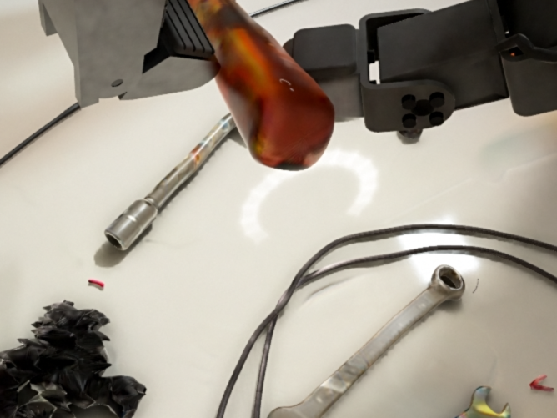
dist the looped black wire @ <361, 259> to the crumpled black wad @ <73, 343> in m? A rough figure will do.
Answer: Around 0.16 metres.
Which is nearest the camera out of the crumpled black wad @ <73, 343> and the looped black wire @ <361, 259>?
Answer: The crumpled black wad.
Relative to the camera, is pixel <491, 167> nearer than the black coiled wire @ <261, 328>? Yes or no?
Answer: No.
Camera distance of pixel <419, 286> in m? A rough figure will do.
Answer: Around 0.36 metres.
